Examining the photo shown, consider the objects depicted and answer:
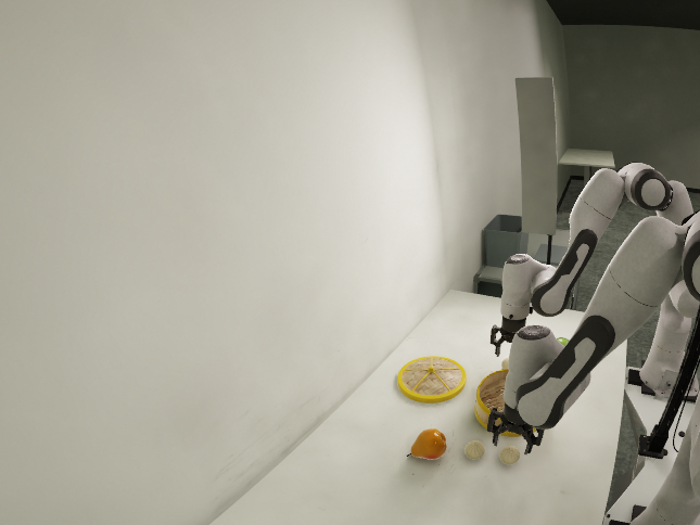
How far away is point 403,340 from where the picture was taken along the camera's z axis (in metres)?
1.467

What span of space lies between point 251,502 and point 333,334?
49.8 centimetres

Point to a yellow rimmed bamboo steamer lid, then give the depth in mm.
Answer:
[424,375], 1196 mm

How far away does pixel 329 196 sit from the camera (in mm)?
1011

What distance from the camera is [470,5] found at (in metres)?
1.745

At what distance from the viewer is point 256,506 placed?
0.835 meters

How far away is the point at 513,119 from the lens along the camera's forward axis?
8.392 feet

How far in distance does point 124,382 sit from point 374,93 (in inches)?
38.80

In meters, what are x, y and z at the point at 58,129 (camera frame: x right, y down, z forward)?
(-0.424, -0.198, 0.467)

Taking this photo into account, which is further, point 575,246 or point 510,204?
point 510,204

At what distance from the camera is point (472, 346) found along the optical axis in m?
1.364

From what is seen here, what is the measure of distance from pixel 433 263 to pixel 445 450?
831 millimetres

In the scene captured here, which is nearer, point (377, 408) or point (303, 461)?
point (303, 461)

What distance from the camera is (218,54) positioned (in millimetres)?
680

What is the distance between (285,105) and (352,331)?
0.655 m

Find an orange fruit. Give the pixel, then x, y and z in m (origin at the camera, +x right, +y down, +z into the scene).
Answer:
[429, 446], at (0.195, 0.439, 0.898)

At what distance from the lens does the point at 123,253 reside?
59.1cm

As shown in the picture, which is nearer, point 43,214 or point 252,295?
point 43,214

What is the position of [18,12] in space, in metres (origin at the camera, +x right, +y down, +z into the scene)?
(-0.468, -0.366, 0.367)
